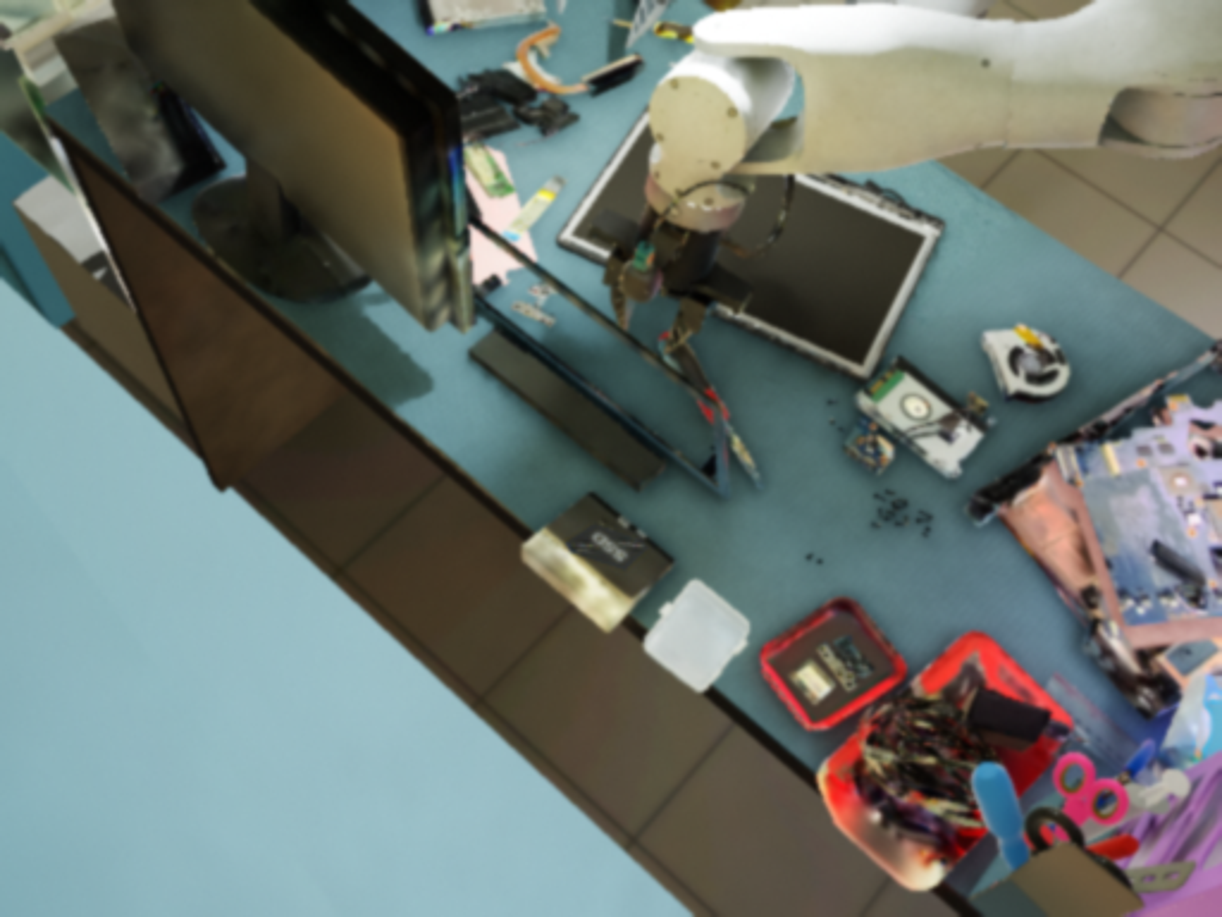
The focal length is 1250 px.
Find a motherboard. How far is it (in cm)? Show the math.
Position in the image: (1142, 548)
Opposite edges: (1137, 430), (1213, 615)
Apparent size = √((1213 − 1137)² + (615 − 430)²) = 200 px
Real size ≈ 17.8 cm
Depth = focal length × real size ÷ apparent size = 1250 × 17.8 ÷ 200 = 111.2 cm
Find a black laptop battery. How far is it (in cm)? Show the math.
Position in the image: (633, 471)
Opposite edges: (480, 339), (653, 478)
Apparent size = √((653 − 480)² + (478 − 339)²) = 222 px
Real size ≈ 20.8 cm
Depth = focal length × real size ÷ apparent size = 1250 × 20.8 ÷ 222 = 117.1 cm
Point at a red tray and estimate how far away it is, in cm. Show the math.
Position in the image: (822, 622)
Opposite edges: (783, 698), (880, 631)
Apparent size = √((880 − 783)² + (698 − 631)²) = 118 px
Real size ≈ 10.0 cm
Depth = focal length × real size ÷ apparent size = 1250 × 10.0 ÷ 118 = 105.9 cm
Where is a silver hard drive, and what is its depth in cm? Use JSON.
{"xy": [917, 399], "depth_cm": 113.6}
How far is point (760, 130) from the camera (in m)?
0.872
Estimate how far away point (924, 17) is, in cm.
83.4
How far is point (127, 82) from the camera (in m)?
1.211
